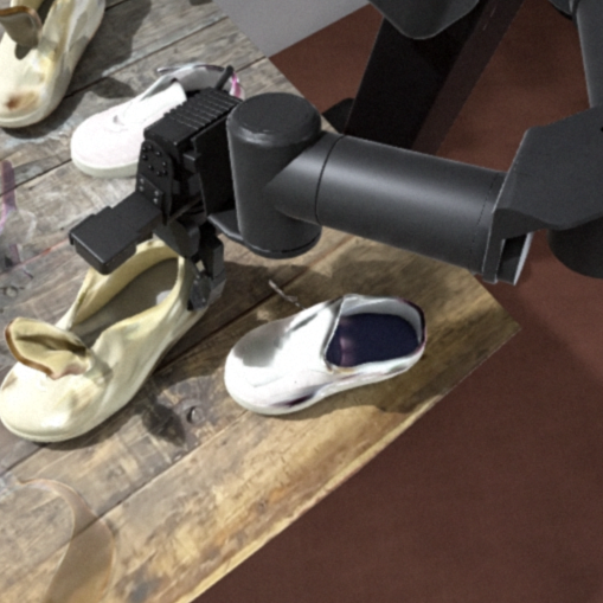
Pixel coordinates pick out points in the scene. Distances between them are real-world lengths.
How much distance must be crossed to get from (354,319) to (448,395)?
3.417 feet

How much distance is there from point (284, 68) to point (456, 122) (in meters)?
0.576

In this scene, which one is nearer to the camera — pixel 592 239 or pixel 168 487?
pixel 592 239

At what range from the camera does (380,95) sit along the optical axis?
121.7 centimetres

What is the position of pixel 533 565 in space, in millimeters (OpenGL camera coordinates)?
(562, -639, -1668)

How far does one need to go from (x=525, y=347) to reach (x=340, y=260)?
1.154m

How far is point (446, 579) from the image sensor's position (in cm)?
162.0

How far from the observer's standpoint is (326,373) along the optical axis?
2.484ft

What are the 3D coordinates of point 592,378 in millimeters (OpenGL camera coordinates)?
(805, -213, -1897)

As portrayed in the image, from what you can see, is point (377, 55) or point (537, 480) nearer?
point (377, 55)

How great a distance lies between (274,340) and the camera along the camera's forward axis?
77.8 cm

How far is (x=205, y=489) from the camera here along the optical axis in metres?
0.768

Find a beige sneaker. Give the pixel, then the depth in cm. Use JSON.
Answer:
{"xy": [52, 32], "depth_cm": 88.0}

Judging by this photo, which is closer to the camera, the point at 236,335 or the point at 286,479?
the point at 286,479

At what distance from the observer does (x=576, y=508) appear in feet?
5.714

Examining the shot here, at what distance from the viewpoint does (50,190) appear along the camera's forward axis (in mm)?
883

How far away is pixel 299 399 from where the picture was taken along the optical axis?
2.578 feet

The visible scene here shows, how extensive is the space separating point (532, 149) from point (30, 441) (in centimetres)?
60.7
